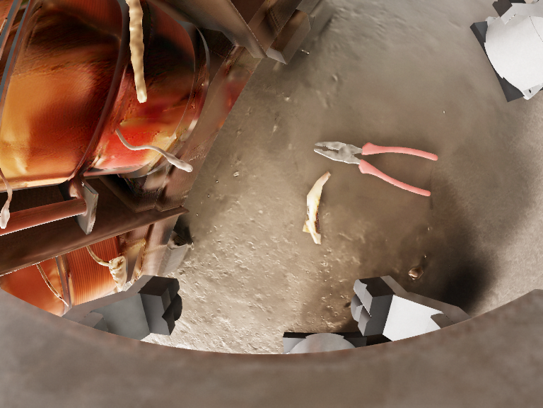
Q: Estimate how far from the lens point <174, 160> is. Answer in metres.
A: 0.156 metres
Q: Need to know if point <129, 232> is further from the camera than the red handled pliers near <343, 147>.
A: No
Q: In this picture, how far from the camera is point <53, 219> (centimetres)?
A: 14.1 centimetres
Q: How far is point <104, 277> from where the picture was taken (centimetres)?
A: 28.0 centimetres
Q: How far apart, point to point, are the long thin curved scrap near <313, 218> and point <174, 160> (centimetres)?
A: 28.3 centimetres
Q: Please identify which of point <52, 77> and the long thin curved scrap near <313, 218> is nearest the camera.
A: Point <52, 77>
